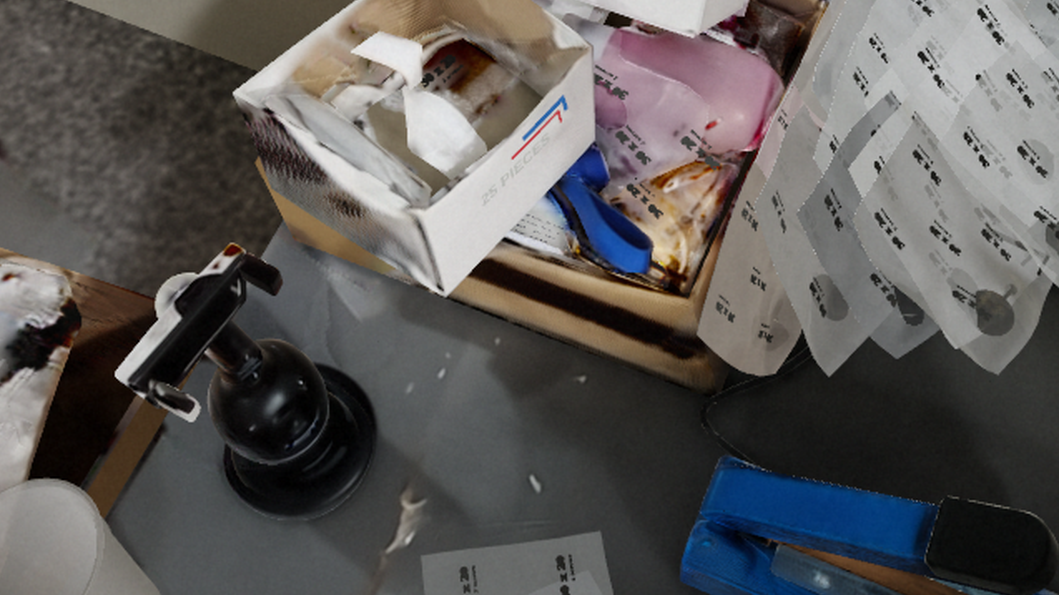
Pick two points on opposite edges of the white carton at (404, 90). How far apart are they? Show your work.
True size ≈ 15.0 cm
Endpoints: (330, 20), (529, 209)
Size in pixels = √((529 − 330)² + (209 − 20)²) = 274 px
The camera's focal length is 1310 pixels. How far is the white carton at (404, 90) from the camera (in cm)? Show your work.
Distance = focal length × true size / size in pixels = 1310 × 15.0 / 274 = 71.7 cm
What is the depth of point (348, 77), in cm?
74.3
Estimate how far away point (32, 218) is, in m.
1.748
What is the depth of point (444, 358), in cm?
81.4
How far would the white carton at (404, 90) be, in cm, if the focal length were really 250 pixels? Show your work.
Distance = focal length × true size / size in pixels = 250 × 15.0 / 274 = 13.7 cm
